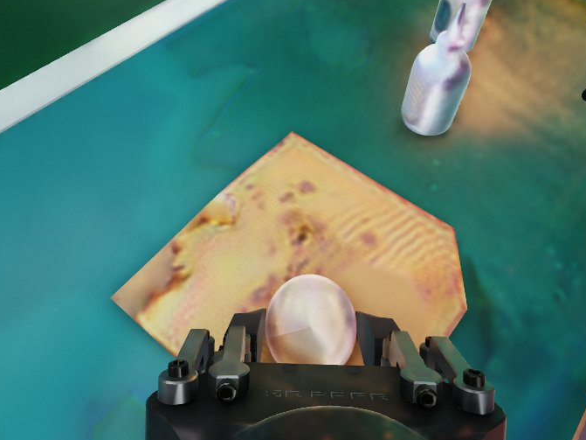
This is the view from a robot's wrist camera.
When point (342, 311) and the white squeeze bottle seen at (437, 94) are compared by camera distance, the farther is the white squeeze bottle seen at (437, 94).
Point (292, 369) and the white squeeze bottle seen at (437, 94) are 219 mm apart.
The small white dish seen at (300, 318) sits 229 mm from the camera.
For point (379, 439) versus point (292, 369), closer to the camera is point (379, 439).
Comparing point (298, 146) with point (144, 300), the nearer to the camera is point (144, 300).
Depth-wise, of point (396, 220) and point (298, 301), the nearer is point (298, 301).
